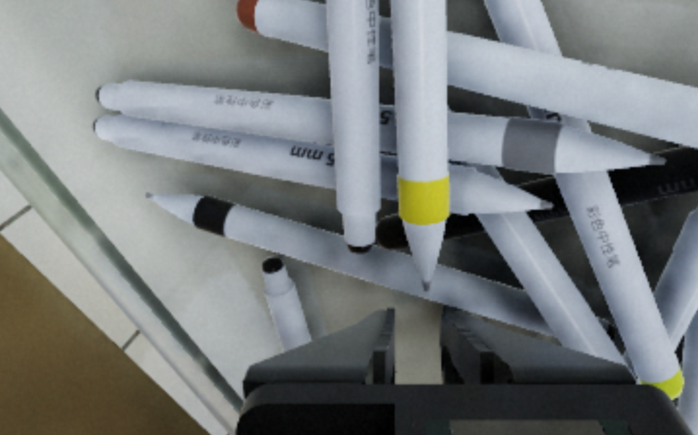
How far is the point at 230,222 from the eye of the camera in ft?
0.591

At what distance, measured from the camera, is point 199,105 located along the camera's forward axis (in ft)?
0.507

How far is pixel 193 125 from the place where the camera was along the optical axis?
0.531ft

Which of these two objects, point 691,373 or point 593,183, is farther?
point 691,373

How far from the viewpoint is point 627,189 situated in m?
0.131

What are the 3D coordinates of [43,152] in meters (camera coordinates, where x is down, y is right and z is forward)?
(-0.021, -0.096, 0.206)

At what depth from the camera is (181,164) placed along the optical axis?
0.188 meters

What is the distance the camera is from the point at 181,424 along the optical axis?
20.9 cm

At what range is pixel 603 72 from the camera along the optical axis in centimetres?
10.8

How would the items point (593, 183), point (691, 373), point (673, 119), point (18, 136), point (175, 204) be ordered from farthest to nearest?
point (18, 136)
point (175, 204)
point (691, 373)
point (593, 183)
point (673, 119)

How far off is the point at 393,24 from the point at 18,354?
0.438 ft

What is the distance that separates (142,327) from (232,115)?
0.118m

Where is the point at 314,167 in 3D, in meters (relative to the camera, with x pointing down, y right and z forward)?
(-0.011, -0.008, 0.145)

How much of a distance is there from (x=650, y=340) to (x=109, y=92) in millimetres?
146

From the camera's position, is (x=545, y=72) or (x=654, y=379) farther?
(x=654, y=379)

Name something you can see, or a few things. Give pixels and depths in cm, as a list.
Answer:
- white marker (592, 214): 12.8 cm
- pen (292, 329): 19.9 cm

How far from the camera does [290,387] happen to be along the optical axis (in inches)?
4.07

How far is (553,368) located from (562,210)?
4.6 cm
